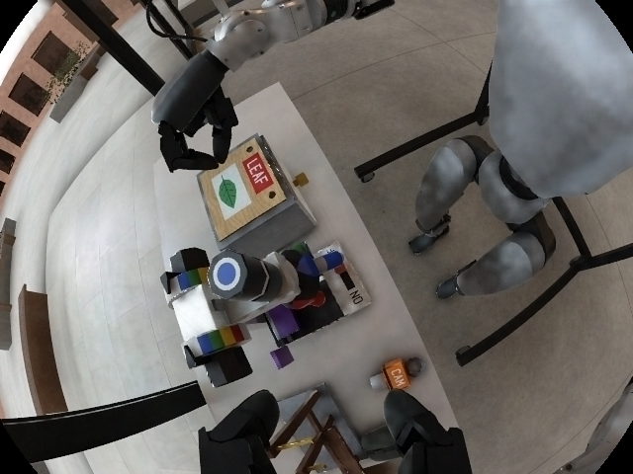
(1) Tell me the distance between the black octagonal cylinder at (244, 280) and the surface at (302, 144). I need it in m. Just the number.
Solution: 0.378
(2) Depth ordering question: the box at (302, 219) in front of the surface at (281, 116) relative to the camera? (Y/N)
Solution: Y
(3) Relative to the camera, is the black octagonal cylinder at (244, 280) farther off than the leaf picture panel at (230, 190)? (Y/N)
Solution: N
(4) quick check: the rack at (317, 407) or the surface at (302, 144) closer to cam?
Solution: rack at (317, 407)
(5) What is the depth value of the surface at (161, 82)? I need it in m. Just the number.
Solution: 0.928
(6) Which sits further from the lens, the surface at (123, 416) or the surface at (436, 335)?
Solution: surface at (436, 335)
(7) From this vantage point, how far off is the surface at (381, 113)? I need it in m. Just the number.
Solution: 1.288
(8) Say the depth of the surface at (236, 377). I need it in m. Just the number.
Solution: 0.176
